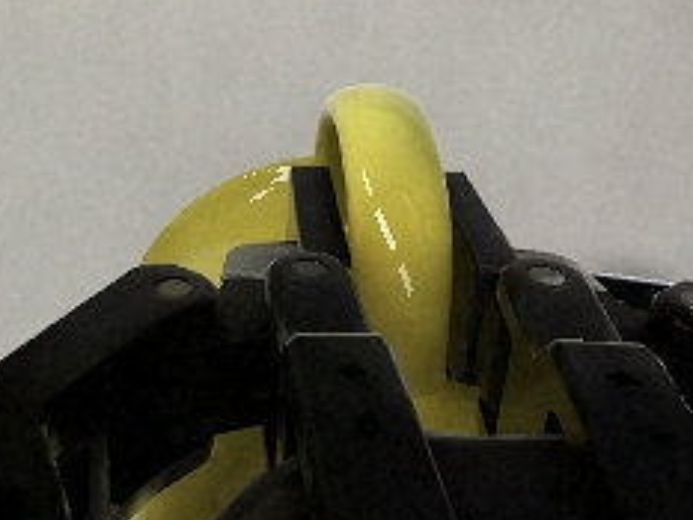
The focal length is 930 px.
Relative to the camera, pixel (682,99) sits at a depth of 28 centimetres.
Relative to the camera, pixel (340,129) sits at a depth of 15 centimetres.
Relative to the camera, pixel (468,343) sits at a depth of 15 centimetres.
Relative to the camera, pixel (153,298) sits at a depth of 12 centimetres.
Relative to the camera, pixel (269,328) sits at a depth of 12 centimetres.
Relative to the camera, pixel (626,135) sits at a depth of 28 centimetres.
